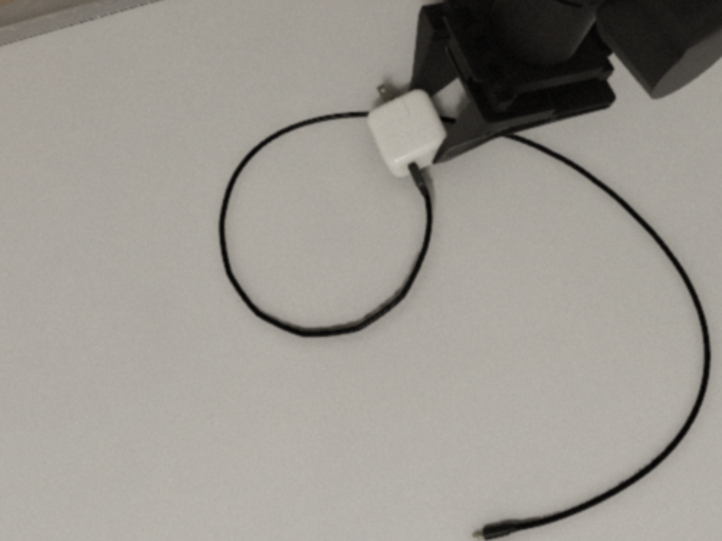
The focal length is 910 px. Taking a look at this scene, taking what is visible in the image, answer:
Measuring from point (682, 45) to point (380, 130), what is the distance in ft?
0.756

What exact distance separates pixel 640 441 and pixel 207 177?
336mm

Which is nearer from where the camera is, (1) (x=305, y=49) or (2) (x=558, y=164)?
(2) (x=558, y=164)

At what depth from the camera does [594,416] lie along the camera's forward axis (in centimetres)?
57.0

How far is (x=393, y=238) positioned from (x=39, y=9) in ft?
1.103

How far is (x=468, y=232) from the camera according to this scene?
613mm

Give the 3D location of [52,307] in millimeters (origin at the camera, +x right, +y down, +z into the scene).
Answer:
(-203, 23, 626)

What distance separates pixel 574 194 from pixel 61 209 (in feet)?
1.163

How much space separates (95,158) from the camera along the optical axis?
0.654 meters

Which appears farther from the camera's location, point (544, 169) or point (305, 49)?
point (305, 49)

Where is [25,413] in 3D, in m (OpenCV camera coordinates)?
(-0.212, 0.089, 0.607)

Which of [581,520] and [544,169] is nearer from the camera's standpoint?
[581,520]

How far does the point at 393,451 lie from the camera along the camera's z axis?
1.892ft

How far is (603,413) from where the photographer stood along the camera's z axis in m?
0.570

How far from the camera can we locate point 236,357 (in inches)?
23.78

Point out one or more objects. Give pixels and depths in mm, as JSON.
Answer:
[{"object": "white charger", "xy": [406, 137], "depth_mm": 591}, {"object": "black charger cable", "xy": [488, 531], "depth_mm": 550}]

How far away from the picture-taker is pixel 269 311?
0.611 metres

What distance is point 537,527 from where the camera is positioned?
1.821 feet
